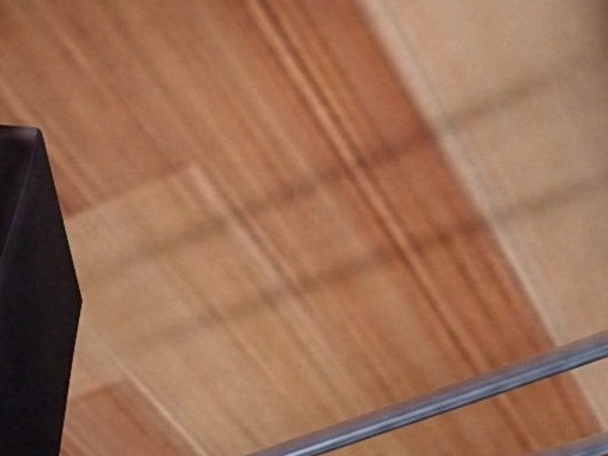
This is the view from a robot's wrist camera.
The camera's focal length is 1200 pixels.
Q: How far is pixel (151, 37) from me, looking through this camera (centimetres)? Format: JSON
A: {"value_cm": 14.3}
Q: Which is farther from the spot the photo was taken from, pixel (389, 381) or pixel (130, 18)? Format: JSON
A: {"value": "pixel (389, 381)"}
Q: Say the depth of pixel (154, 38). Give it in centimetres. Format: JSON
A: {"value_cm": 14.3}
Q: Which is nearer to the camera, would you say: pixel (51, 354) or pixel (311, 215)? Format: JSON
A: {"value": "pixel (51, 354)"}
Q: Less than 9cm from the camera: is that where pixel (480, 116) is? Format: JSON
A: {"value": false}
